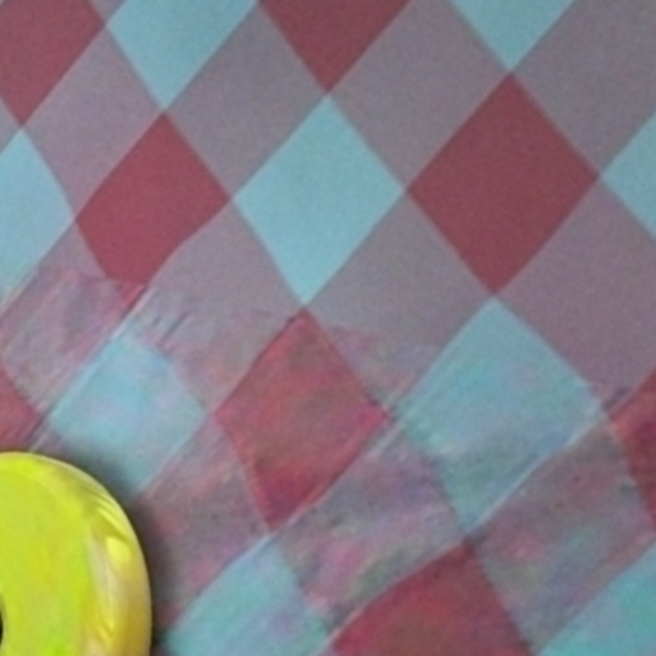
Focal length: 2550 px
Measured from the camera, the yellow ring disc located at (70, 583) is 507mm away.
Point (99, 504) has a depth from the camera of 512mm.
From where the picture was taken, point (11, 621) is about 515mm away.
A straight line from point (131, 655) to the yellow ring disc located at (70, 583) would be 19mm long.
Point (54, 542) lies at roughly 512mm from the camera.
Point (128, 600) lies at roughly 502mm from the camera.
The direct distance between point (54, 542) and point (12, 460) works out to 24mm.
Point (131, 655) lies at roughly 501mm from the camera.
